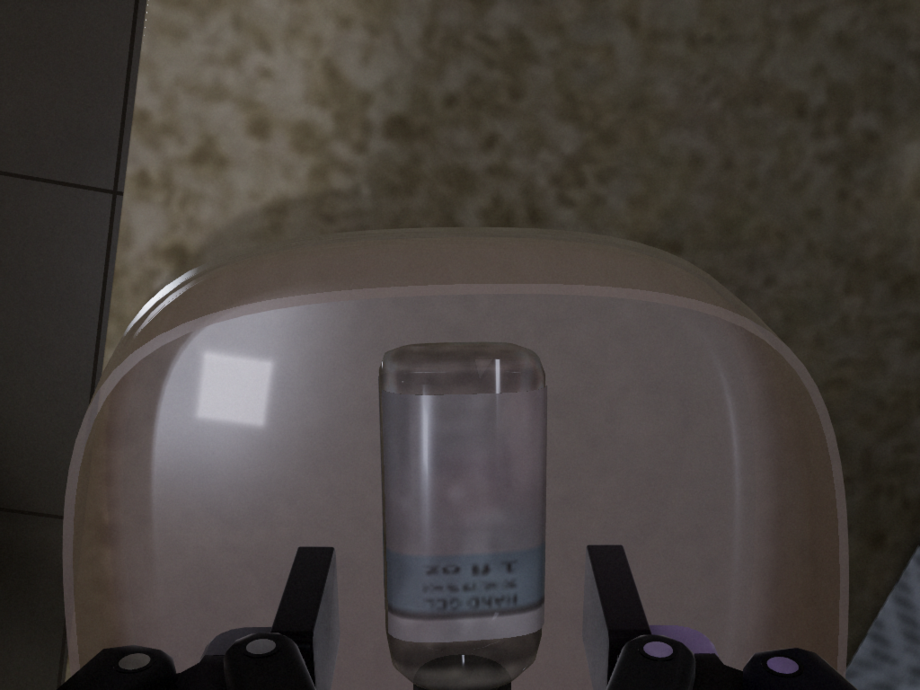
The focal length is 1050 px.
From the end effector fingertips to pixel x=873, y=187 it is 12.8cm.
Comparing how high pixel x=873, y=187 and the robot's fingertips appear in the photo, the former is higher.
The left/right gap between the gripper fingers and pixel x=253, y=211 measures 4.5cm to the left.
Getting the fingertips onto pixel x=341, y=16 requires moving 2.5cm to the left, 11.5cm up and 2.9cm forward.
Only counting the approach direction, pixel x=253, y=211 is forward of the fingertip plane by 2.7cm.
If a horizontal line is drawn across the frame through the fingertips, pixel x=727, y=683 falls below it.
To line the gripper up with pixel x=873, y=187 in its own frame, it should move 9.3cm to the right and 7.9cm up.
